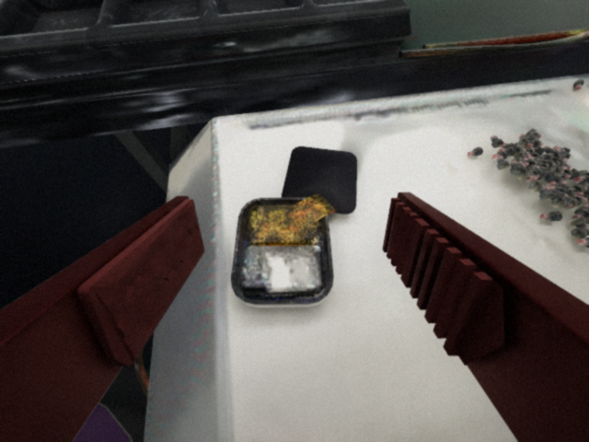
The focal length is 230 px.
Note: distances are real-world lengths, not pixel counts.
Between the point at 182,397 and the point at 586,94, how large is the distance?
11.68 inches

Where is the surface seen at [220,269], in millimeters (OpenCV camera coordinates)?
(-32, 21, 97)

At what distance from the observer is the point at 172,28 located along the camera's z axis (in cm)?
13.0

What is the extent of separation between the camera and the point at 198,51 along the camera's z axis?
0.453 ft

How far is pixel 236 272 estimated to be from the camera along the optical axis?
87 mm

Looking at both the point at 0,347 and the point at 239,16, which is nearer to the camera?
the point at 0,347

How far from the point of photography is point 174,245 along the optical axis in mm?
63

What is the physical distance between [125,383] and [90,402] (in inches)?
26.81

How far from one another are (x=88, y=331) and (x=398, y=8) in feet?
0.699

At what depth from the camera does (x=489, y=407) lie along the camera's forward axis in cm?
7.5

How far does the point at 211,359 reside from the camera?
0.084m

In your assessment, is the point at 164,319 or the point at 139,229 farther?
the point at 164,319

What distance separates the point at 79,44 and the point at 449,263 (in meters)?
0.197

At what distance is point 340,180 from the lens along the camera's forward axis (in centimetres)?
11.3

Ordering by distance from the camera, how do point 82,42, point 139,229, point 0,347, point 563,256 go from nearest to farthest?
1. point 0,347
2. point 139,229
3. point 563,256
4. point 82,42

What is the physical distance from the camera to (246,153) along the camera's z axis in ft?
0.422

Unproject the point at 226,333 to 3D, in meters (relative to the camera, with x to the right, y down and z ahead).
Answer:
(-0.025, 0.042, 0.085)
